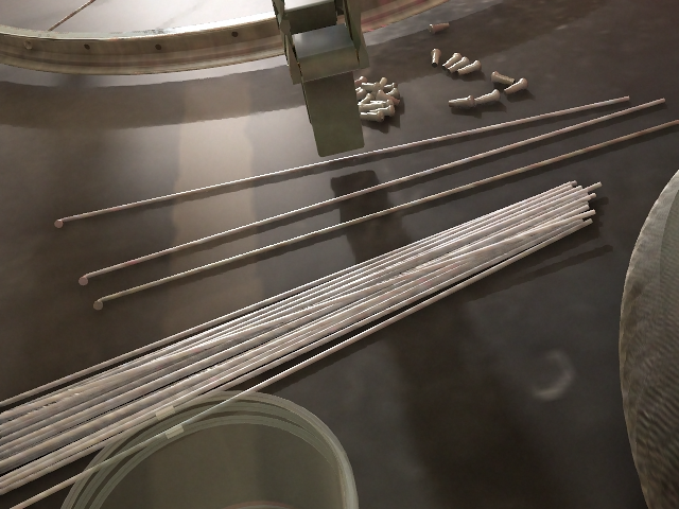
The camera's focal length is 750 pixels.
Judging by eye, the surface at (488, 246) is 12.1 inches from the camera.
Judging by eye, the spoked bicycle wheel at (107, 50) is 20.0 inches from the camera.
Judging by eye, the spoke at (61, 222) is 15.1 inches from the camera.
Judging by eye, the surface at (257, 373) is 11.2 inches from the camera.
Judging by eye, the surface at (160, 358) is 11.4 inches from the camera.
